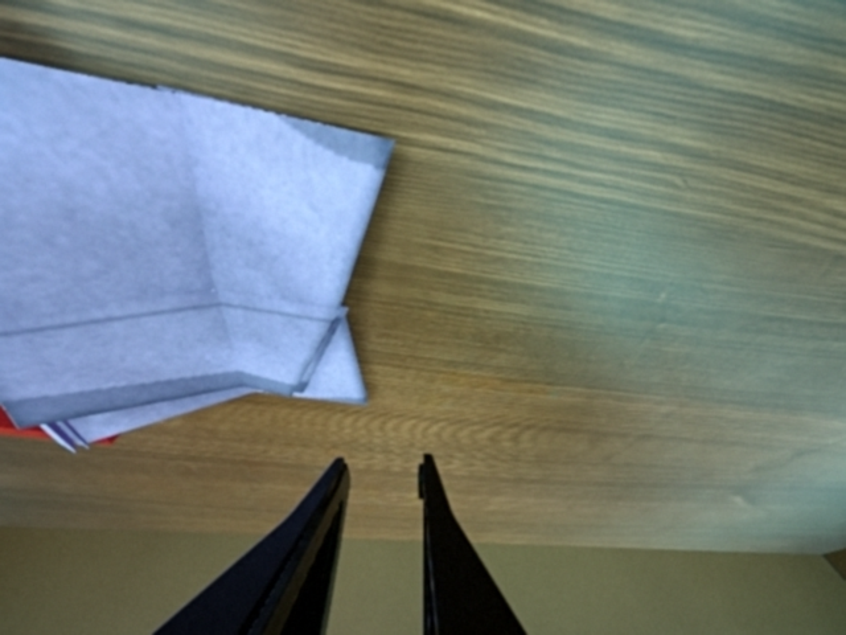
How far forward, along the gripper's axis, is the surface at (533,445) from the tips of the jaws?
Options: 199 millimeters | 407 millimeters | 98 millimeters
98 millimeters
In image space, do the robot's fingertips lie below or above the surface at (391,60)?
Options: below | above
below
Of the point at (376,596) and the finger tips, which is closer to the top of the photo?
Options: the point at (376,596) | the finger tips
the finger tips
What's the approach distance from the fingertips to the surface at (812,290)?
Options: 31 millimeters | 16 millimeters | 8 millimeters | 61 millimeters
61 millimeters
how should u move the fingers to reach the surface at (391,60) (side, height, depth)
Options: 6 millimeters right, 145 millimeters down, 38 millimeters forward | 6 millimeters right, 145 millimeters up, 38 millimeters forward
6 millimeters right, 145 millimeters up, 38 millimeters forward
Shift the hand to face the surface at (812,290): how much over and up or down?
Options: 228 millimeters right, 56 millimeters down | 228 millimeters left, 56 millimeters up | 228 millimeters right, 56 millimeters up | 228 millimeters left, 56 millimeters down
228 millimeters right, 56 millimeters up
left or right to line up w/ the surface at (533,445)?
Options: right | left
right
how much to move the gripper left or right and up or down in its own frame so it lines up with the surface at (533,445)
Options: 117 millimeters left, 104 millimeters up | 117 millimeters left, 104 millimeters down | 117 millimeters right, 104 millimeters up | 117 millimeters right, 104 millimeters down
117 millimeters right, 104 millimeters down
